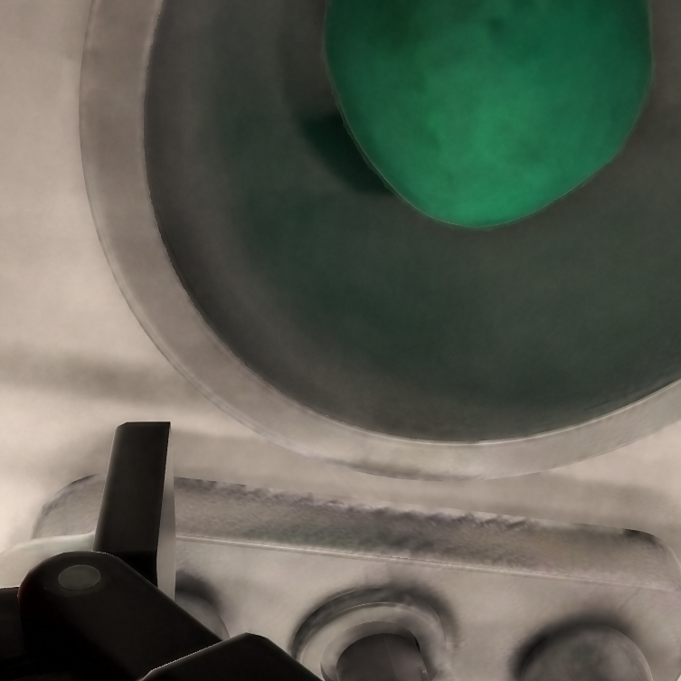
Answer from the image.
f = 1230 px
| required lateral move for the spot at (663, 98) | right |
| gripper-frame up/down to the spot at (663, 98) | 25 millimetres up |
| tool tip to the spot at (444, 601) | 103 millimetres |
